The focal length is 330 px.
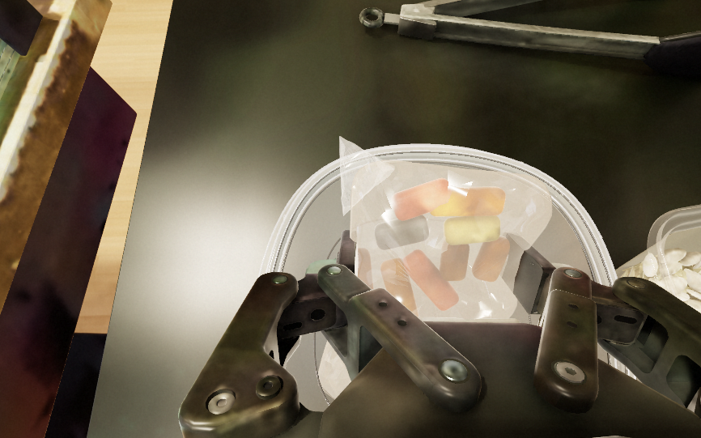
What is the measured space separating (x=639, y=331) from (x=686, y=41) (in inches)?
11.26

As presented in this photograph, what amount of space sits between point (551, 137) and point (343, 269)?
9.56 inches

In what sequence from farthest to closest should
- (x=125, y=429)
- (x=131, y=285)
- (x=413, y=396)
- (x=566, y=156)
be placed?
(x=566, y=156), (x=131, y=285), (x=125, y=429), (x=413, y=396)

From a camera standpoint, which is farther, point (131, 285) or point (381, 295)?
point (131, 285)

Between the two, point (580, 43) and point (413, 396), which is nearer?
point (413, 396)

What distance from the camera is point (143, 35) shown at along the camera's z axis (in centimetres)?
129.3

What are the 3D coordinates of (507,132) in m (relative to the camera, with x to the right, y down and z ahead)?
(0.132, -0.071, 0.273)

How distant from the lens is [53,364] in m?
0.253

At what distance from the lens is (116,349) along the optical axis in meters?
0.225

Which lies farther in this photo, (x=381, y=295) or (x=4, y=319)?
(x=4, y=319)

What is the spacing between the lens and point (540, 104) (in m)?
0.281

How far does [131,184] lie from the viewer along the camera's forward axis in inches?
42.13

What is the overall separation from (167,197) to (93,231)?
3.34 inches

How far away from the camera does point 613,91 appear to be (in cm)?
28.3

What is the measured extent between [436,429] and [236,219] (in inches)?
8.68

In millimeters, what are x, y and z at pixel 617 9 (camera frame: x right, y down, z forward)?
(259, -202, 316)

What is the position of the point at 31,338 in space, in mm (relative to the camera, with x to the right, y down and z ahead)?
(-222, 84, 238)

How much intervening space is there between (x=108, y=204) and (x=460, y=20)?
0.351 m

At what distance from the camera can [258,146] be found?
0.908ft

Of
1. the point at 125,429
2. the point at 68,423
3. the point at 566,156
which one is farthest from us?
the point at 68,423

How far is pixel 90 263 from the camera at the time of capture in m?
0.287

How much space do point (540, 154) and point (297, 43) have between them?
23.6 cm

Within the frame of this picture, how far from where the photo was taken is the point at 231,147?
27.8 centimetres
